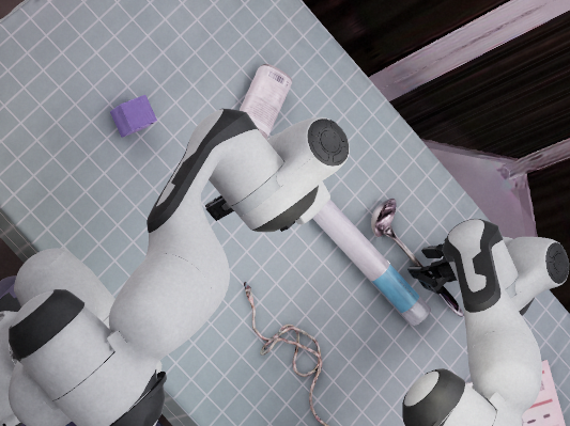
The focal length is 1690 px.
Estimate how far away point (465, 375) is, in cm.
309.3
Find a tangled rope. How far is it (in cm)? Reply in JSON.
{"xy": [247, 287], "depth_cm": 290.4}
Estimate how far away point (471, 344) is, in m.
2.570
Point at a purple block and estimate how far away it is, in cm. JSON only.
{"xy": [133, 111], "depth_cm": 282.1}
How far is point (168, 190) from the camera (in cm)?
218.8
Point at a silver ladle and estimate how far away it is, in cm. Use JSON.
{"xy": [379, 219], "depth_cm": 306.5}
